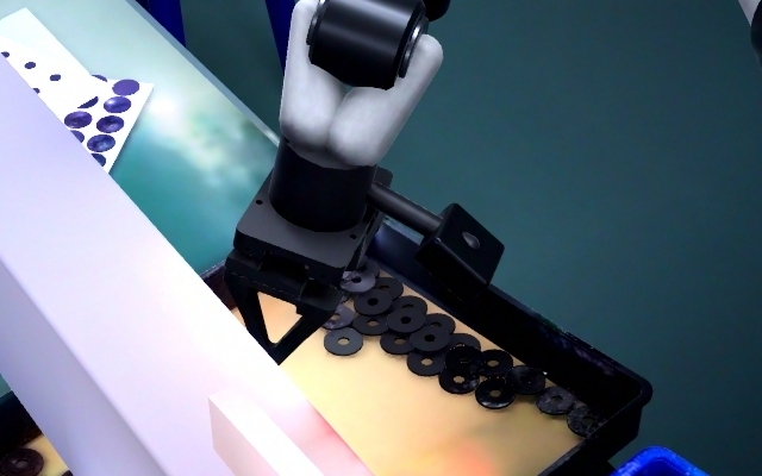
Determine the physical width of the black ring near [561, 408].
~3 cm.
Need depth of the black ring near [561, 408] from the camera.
~133 cm.
